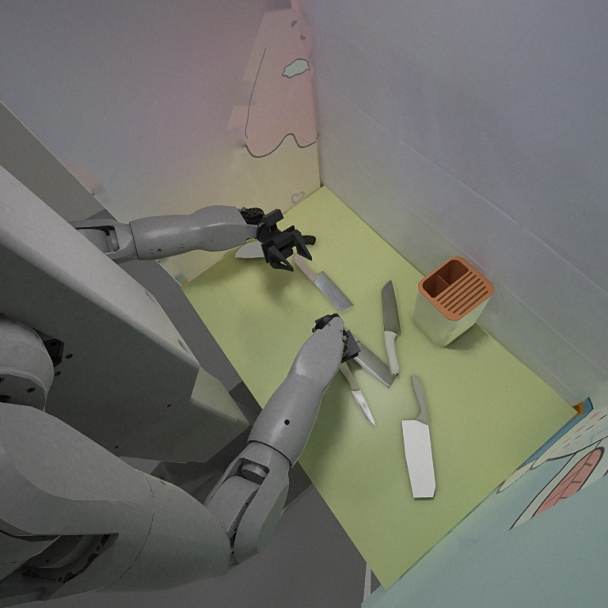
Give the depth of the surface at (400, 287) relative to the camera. Approximately 118.1 centimetres.
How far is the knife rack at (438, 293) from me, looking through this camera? It's roughly 104.6 centimetres from the lens.
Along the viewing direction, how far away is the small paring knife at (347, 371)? The small paring knife at (347, 371) sits about 108.8 centimetres away.
